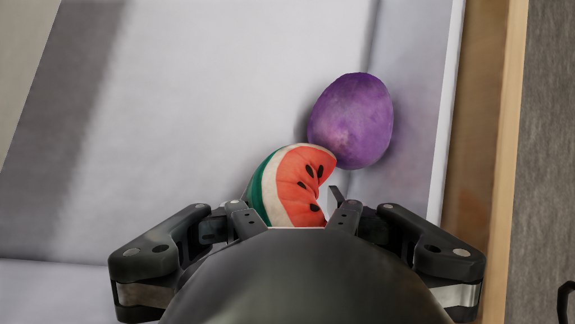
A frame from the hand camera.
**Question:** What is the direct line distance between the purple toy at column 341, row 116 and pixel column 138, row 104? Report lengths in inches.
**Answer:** 6.1 in

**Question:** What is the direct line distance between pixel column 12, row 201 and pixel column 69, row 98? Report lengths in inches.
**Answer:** 3.0 in

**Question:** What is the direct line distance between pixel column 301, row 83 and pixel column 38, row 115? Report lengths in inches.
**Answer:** 7.9 in

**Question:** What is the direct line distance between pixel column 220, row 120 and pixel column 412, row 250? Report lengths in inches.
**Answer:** 6.6 in

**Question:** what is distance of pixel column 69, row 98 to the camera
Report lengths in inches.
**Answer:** 6.9 in

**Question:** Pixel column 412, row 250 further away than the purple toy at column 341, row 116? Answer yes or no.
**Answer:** no

